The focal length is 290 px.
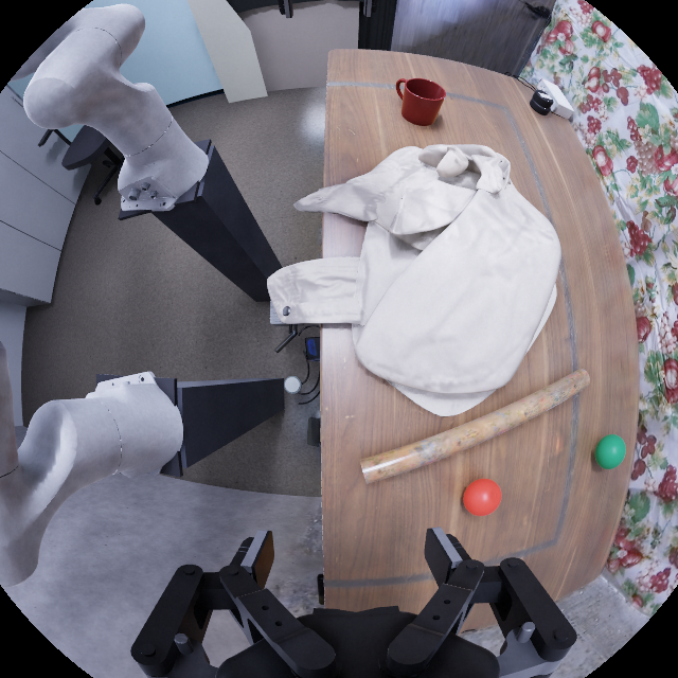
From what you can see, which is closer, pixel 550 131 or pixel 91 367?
pixel 550 131

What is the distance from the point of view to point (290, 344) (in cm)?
130.7

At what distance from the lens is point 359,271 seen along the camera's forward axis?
430mm

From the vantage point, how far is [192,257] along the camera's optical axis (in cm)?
136.6

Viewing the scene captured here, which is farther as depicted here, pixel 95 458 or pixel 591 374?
pixel 591 374

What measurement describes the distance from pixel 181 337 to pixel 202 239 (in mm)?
838

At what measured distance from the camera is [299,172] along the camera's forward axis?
4.644 ft

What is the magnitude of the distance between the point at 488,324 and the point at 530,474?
0.987 feet

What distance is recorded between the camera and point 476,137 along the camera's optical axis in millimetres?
476

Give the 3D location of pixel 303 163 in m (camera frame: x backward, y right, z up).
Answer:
(-1.423, -0.201, 0.995)

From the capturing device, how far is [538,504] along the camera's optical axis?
0.389m

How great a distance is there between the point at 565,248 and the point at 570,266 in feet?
0.130

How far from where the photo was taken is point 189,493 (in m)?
1.093

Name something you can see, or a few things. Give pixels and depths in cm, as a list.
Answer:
- red cup (422, 108): 42.6 cm
- wrapping paper roll (391, 460): 37.4 cm
- red ball (487, 495): 34.3 cm
- off-white jacket (452, 253): 34.3 cm
- green ball (612, 449): 34.0 cm

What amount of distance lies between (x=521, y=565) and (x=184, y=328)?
4.988 feet

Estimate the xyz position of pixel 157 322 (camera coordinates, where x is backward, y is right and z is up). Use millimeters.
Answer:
(-1329, -970, 88)

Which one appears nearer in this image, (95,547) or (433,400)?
(433,400)

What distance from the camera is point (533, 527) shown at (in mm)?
384
